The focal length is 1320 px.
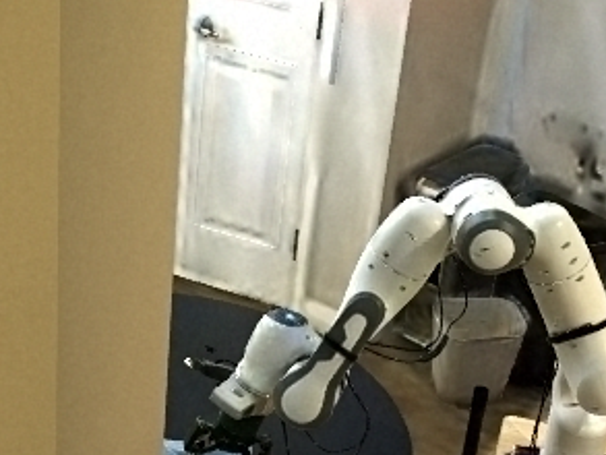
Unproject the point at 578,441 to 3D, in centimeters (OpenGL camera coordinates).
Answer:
(47.2, -36.7, -223.7)

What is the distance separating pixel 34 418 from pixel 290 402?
1.03 metres

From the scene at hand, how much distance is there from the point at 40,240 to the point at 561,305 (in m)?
1.25

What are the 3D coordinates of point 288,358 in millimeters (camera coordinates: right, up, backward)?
(-24, -220, -2206)

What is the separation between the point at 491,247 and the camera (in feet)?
6.59

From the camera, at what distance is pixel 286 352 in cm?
219.8

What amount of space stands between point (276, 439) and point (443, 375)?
1.49m

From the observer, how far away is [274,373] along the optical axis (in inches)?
87.02

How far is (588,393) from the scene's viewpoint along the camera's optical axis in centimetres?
211.4

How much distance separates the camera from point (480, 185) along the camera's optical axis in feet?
6.93

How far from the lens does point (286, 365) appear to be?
221.1 centimetres

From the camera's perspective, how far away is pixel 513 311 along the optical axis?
411.2 centimetres

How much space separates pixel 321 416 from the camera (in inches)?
83.65

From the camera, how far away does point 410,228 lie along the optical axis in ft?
6.80

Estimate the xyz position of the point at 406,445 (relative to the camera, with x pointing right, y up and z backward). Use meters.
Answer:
(0.208, -0.438, -2.635)
